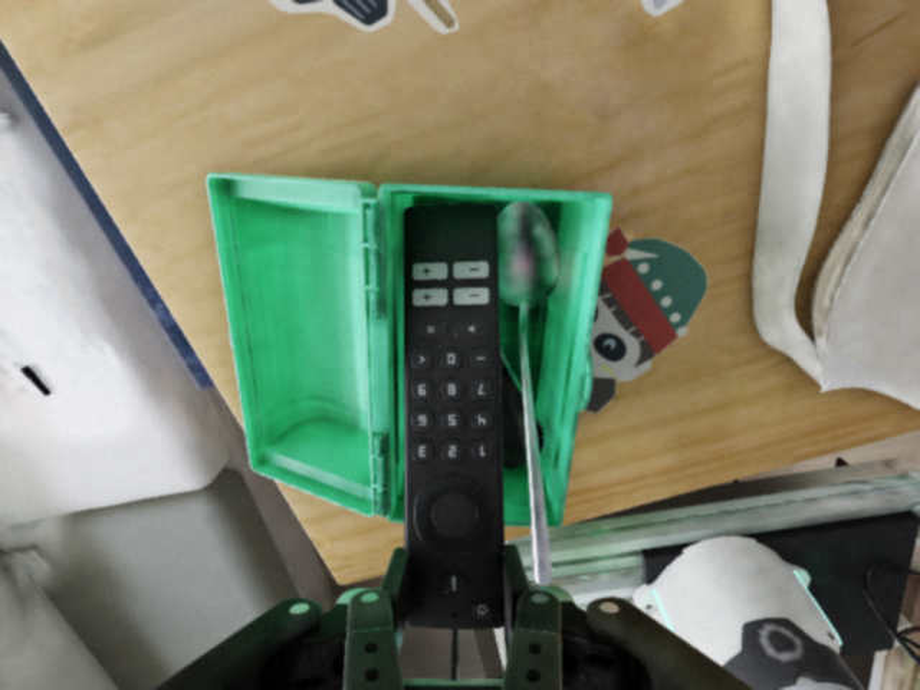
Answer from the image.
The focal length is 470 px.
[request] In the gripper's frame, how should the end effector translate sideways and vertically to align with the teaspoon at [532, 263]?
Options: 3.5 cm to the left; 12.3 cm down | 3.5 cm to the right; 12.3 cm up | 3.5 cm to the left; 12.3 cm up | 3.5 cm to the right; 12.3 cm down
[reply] 3.5 cm to the right; 12.3 cm up
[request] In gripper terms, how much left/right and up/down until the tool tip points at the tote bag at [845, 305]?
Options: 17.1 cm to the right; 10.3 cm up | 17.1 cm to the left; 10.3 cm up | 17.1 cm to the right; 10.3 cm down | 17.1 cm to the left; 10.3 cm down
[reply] 17.1 cm to the right; 10.3 cm up
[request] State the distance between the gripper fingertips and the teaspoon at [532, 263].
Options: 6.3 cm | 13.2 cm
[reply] 13.2 cm
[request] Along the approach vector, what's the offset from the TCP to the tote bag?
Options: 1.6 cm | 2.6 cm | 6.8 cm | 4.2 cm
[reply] 2.6 cm
